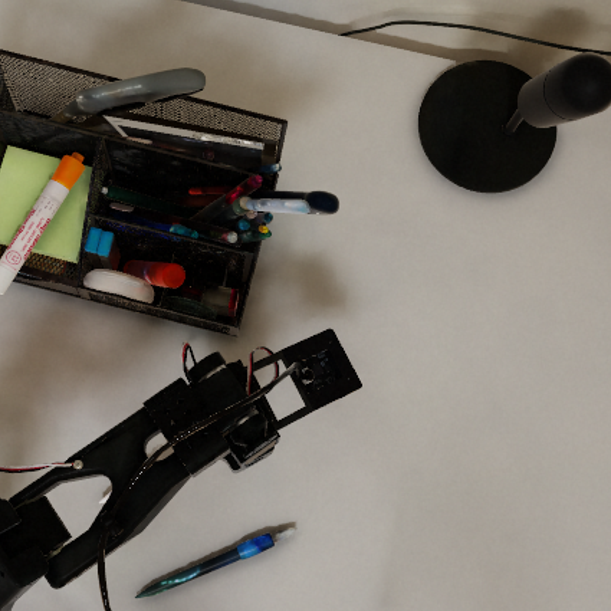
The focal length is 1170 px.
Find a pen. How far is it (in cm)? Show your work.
Location: (176, 580)
Edges: (135, 597), (297, 528)
Size in the image = sqrt((297 - 135)^2 + (597 - 528)^2) = 176 px
Physical size: about 13.1 cm
Distance from the camera = focal length * physical size / size in the image = 1170 * 13.1 / 176 = 87.1 cm
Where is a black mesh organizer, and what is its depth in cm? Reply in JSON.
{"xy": [39, 134], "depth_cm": 86.9}
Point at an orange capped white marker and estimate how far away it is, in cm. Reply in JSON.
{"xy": [0, 272], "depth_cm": 85.3}
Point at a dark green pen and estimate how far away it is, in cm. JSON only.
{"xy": [120, 194], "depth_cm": 88.0}
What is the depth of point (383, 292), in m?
0.94
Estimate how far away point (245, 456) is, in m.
0.70
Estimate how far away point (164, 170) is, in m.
0.88
